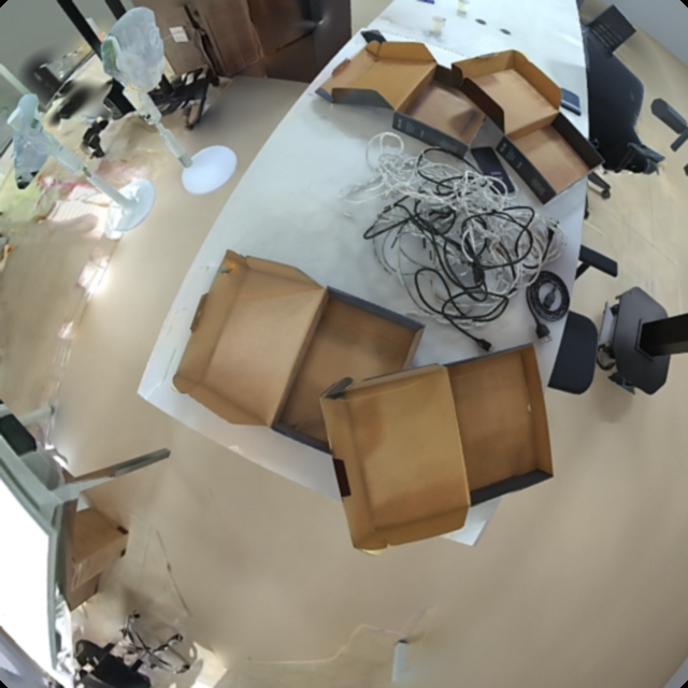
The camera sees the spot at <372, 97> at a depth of 761 millimeters.
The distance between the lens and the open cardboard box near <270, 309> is 758 millimeters.
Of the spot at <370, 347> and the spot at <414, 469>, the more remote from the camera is the spot at <370, 347>.
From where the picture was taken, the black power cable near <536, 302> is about 780 millimeters away.
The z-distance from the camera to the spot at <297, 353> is 709 millimeters.
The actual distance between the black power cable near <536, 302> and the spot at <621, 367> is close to 991 millimeters.
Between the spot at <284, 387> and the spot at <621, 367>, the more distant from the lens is the spot at <621, 367>.
